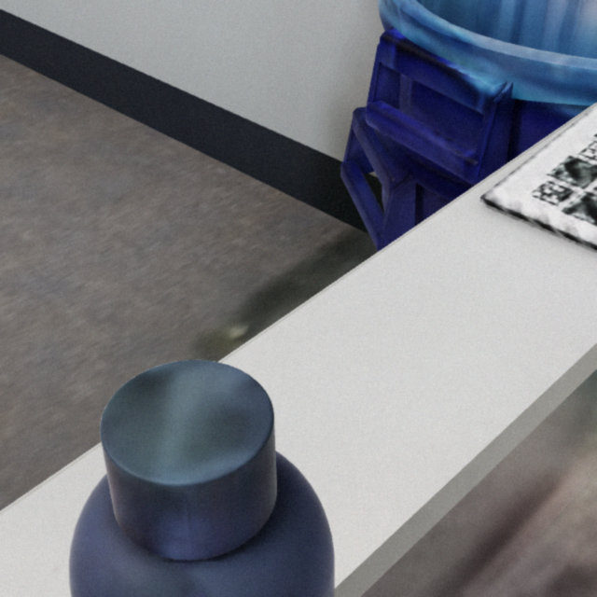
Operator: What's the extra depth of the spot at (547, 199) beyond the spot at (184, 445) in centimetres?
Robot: 46.8 cm
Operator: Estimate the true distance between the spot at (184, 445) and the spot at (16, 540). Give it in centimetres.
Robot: 29.2 cm
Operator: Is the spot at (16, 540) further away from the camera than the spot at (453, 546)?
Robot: nope
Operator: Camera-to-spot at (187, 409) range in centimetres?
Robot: 25.2 cm
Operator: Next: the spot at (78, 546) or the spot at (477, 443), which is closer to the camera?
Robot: the spot at (78, 546)
